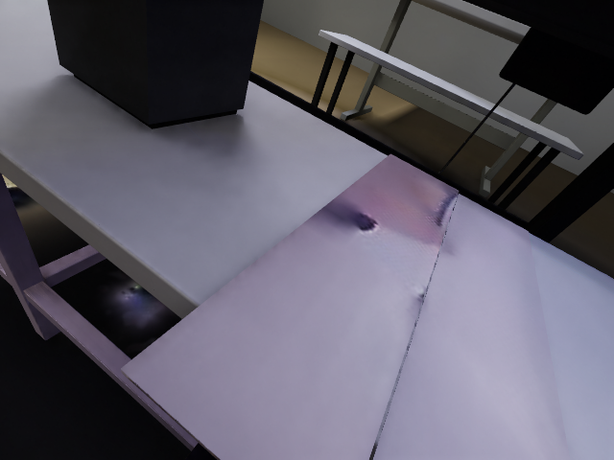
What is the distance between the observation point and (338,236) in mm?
198

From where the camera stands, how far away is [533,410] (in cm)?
14.8

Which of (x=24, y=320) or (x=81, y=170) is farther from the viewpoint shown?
(x=24, y=320)

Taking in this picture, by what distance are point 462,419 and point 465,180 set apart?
6.280 ft

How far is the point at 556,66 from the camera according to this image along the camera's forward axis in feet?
2.178

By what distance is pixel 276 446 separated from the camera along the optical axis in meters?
0.100

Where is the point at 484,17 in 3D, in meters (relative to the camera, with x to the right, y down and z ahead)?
(0.813, -0.971, 1.321)

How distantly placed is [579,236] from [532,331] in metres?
2.084

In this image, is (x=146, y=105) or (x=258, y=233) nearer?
(x=258, y=233)

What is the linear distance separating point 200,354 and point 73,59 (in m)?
0.266

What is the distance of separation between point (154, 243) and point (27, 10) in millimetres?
400

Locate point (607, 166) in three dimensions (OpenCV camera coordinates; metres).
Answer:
(0.597, -0.127, 0.574)

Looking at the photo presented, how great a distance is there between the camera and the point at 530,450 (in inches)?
5.16

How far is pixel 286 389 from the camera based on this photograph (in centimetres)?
11.4

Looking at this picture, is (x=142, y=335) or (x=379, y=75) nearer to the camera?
(x=142, y=335)

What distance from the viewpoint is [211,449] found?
0.307 feet

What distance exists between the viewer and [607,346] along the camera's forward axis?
0.212 meters
